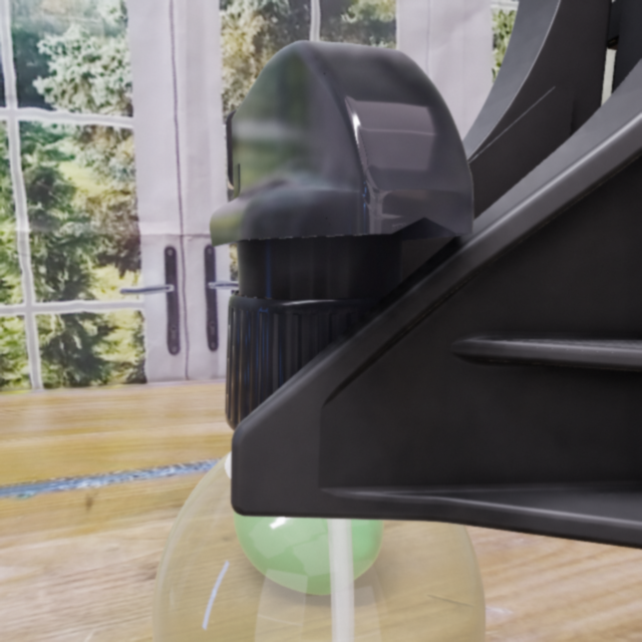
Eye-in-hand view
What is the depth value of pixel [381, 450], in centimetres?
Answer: 7.2 cm
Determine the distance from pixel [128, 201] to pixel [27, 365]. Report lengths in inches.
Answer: 8.4 in
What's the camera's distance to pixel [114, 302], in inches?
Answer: 24.1 in
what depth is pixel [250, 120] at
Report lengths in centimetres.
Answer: 9.7 cm
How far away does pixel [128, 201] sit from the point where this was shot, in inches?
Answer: 23.8 in
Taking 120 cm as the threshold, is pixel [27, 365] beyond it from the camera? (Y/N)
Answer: N
